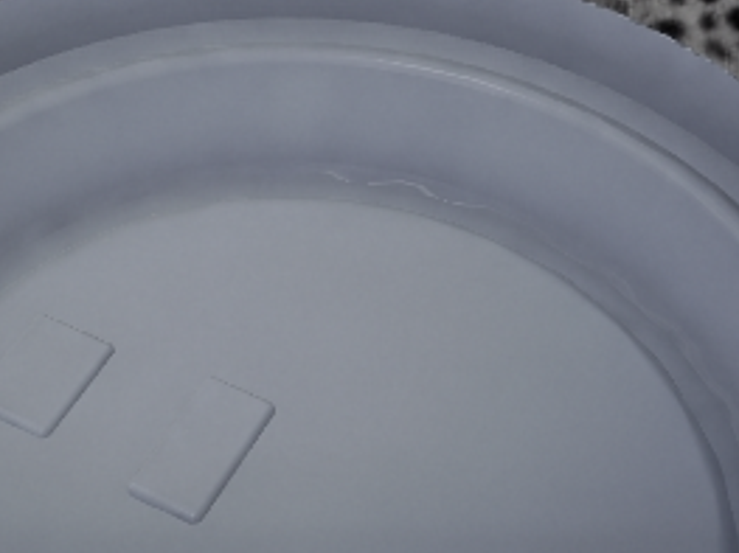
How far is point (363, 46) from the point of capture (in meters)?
0.14

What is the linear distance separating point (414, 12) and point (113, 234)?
0.03 meters

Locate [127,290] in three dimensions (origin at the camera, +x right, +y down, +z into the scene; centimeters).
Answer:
(-1.8, 0.1, 13.0)

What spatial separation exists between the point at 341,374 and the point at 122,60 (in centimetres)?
3.1

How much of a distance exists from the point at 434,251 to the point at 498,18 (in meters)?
0.02

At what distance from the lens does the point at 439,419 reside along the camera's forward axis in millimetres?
124

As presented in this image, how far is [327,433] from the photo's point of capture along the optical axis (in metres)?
0.12

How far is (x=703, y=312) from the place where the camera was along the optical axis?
0.427 feet

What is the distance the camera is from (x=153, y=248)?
0.13 m

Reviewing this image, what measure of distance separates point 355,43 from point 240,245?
0.063 ft

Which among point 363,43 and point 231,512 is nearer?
point 231,512

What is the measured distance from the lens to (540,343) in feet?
0.42

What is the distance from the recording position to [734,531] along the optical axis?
0.397 ft

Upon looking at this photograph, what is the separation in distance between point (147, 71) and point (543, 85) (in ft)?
0.10

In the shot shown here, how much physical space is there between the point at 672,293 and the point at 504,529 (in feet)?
0.08

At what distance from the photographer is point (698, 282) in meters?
0.13

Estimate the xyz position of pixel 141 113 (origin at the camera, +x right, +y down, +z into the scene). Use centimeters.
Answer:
(-1.8, -1.3, 13.5)

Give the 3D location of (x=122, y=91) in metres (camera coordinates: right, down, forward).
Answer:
(-0.019, -0.015, 0.133)

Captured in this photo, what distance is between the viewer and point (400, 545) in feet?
0.38
